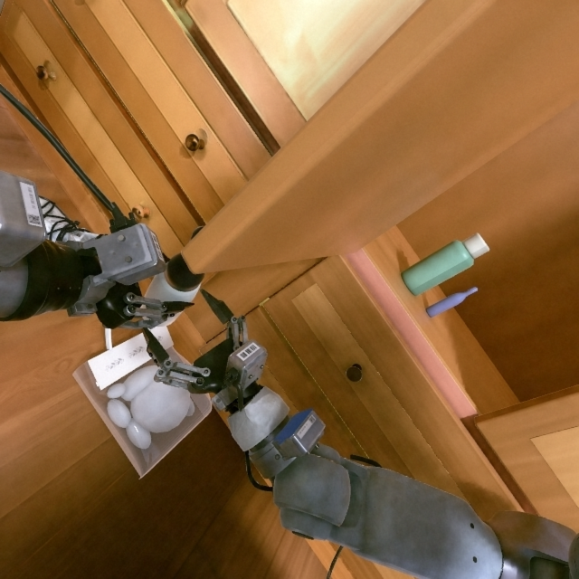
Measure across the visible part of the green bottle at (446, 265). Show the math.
True size ≈ 6.1 cm
Opposite edges: (437, 250), (453, 276)
Size in pixels = √((453 - 437)² + (276 - 250)²) = 31 px
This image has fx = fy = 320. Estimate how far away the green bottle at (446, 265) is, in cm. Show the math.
Depth = focal length · true size / size in pixels = 320 · 6.1 / 31 = 63.0 cm
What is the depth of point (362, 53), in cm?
45.0
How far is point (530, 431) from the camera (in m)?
0.50
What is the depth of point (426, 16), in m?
0.13
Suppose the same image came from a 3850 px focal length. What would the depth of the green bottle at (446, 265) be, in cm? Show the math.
Depth = focal length · true size / size in pixels = 3850 · 6.1 / 31 = 757.6 cm
